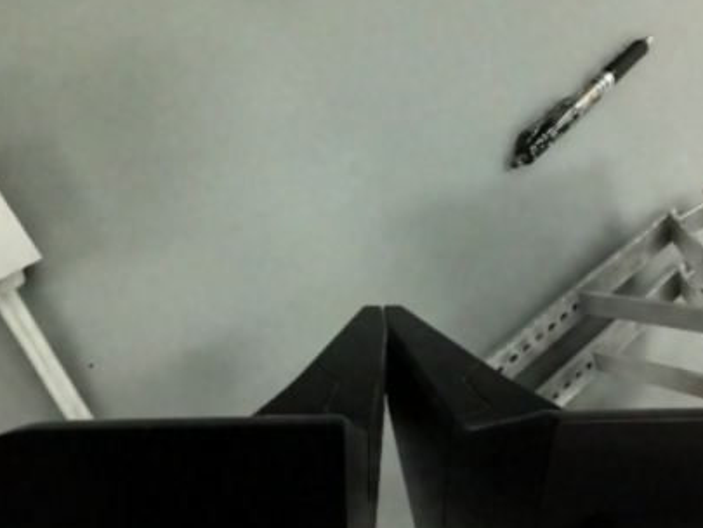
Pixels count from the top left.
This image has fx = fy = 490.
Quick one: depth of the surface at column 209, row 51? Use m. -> Close to 0.186 m.
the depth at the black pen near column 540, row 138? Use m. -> It's about 0.265 m away.
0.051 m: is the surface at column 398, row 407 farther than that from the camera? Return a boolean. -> True
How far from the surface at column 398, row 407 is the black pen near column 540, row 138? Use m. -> Straight line: 0.221 m.
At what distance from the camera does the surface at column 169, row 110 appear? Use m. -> Around 0.181 m.
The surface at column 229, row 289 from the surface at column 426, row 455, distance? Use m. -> Straight line: 0.142 m.
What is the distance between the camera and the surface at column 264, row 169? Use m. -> 0.201 m, roughly.
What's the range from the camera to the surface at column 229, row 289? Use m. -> I'd estimate 0.199 m.
